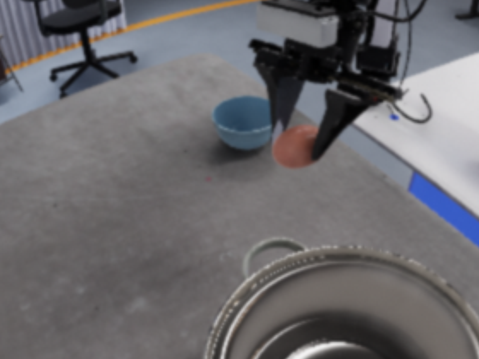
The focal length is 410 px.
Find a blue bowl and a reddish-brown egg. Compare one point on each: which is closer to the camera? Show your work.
Blue bowl: pixel (254, 111), depth ≈ 73.4 cm
Reddish-brown egg: pixel (291, 141), depth ≈ 39.7 cm
Depths: 39.7 < 73.4
Answer: reddish-brown egg
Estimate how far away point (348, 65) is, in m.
0.358
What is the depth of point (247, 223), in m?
0.580
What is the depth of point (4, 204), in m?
0.583
